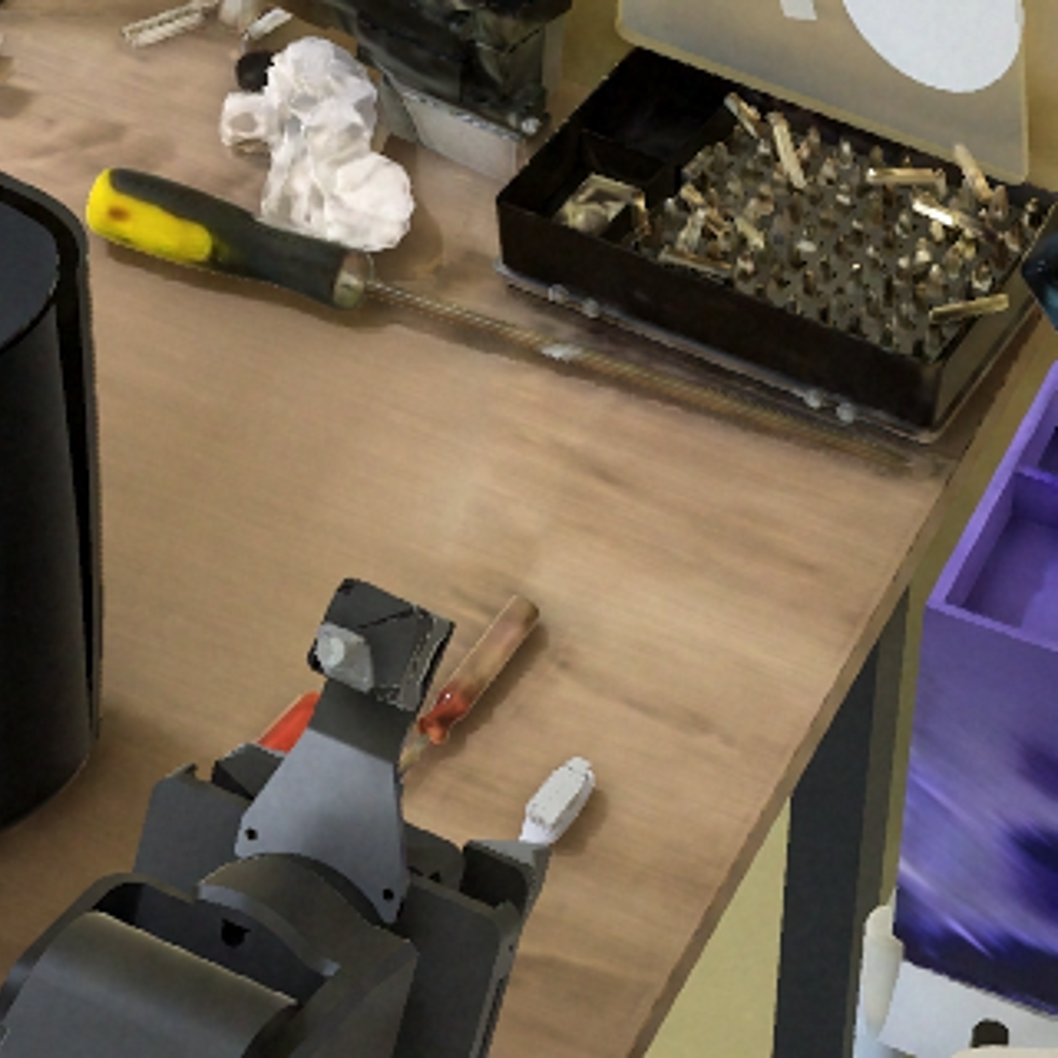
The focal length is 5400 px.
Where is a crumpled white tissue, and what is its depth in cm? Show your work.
Location: (332, 170)
Edge pixels: (264, 188), (386, 119)
Span in the image = sqrt((386 - 264)**2 + (188 - 119)**2) = 140 px
Real span ~ 5.0 cm
Depth = focal length * real span / span in the image = 5400 * 5.0 / 140 = 192.9 cm
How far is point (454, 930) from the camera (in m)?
1.36
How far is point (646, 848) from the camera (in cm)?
170.2
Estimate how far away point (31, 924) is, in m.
1.69
